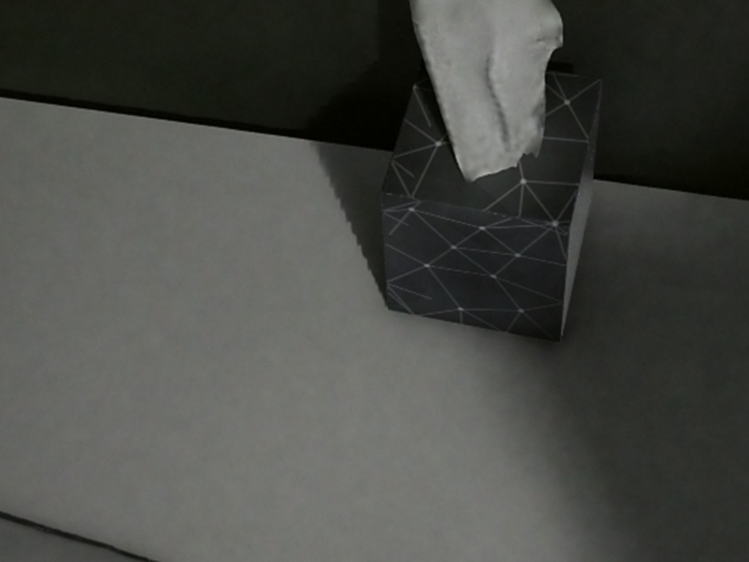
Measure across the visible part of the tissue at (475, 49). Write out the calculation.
Real size ≈ 8.4 cm
Endpoints: (425, 66), (561, 22)
Size in pixels = √((561 - 425)² + (66 - 22)²) = 143 px
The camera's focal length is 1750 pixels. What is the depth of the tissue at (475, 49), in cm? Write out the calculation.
Distance = focal length × real size / size in pixels = 1750 × 8.4 / 143 = 102.8 cm
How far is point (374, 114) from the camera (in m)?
1.157
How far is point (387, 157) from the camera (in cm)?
114.0
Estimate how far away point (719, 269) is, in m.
1.088
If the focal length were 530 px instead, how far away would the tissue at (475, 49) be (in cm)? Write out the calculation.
Distance = focal length × real size / size in pixels = 530 × 8.4 / 143 = 31.1 cm
